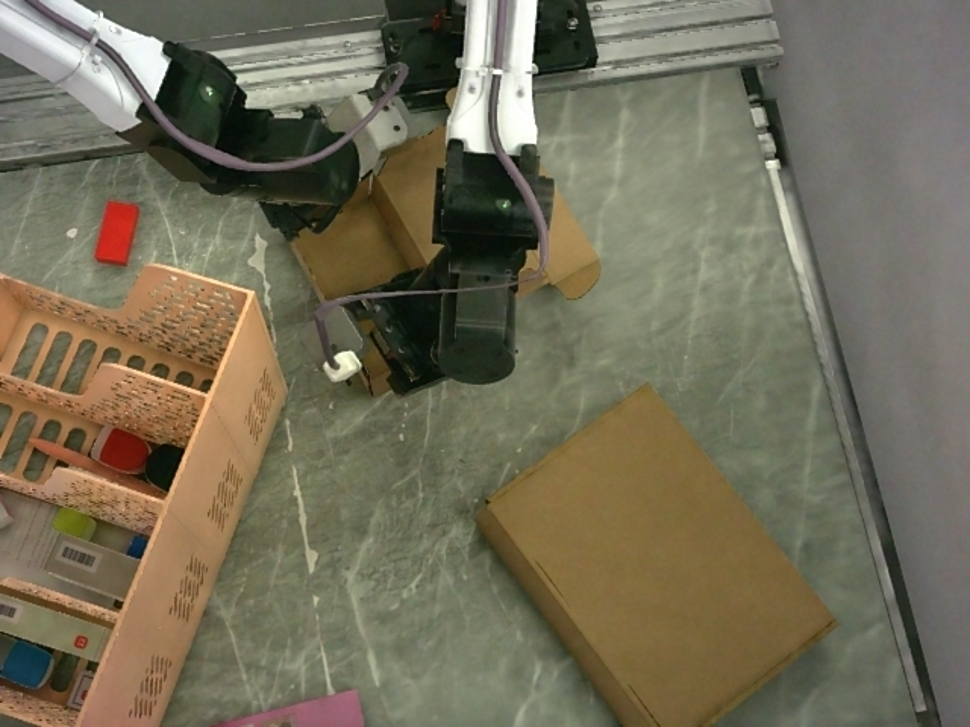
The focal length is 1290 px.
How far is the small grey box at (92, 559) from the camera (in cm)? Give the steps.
True span ≈ 3.6 cm
Endpoints: (83, 587), (98, 545)
Apparent span = √((98 − 83)² + (587 − 545)²) = 45 px
Distance from the camera = focal length × true span / apparent span = 1290 × 3.6 / 45 = 103.2 cm
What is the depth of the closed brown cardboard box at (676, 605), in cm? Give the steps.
True span ≈ 26.3 cm
Endpoints: (554, 449), (748, 696)
Apparent span = √((748 − 554)² + (696 − 449)²) = 314 px
Distance from the camera = focal length × true span / apparent span = 1290 × 26.3 / 314 = 108.0 cm
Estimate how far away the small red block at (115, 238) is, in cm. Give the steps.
True span ≈ 6.2 cm
Endpoints: (109, 264), (124, 203)
Apparent span = √((124 − 109)² + (264 − 203)²) = 63 px
Distance from the camera = focal length × true span / apparent span = 1290 × 6.2 / 63 = 127.0 cm
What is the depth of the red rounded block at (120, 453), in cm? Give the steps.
True span ≈ 3.5 cm
Endpoints: (114, 469), (129, 431)
Apparent span = √((129 − 114)² + (469 − 431)²) = 41 px
Distance from the camera = focal length × true span / apparent span = 1290 × 3.5 / 41 = 110.1 cm
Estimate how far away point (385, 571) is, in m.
1.15
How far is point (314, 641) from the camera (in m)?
1.13
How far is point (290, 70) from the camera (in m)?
1.29
